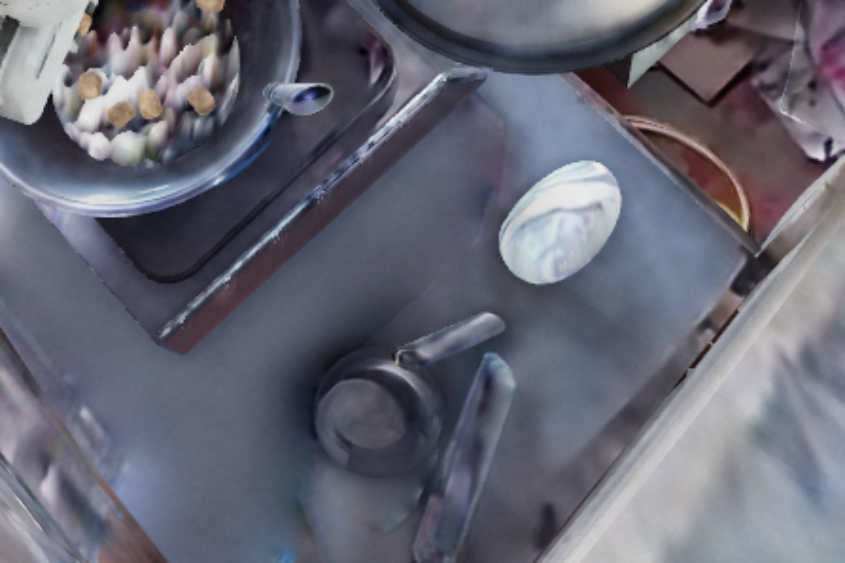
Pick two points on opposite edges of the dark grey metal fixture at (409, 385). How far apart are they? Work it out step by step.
Actual size: about 8.7 cm
Edges: (353, 351), (442, 405)
Apparent size = sqrt((442 - 353)^2 + (405 - 351)^2) = 104 px
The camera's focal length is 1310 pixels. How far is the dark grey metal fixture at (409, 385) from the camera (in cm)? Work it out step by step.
Distance = focal length * actual size / apparent size = 1310 * 8.7 / 104 = 109.6 cm
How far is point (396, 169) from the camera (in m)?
1.160
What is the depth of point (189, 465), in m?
1.127
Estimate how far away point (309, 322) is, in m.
1.139
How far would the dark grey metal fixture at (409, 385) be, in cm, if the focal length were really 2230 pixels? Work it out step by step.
Distance = focal length * actual size / apparent size = 2230 * 8.7 / 104 = 186.5 cm
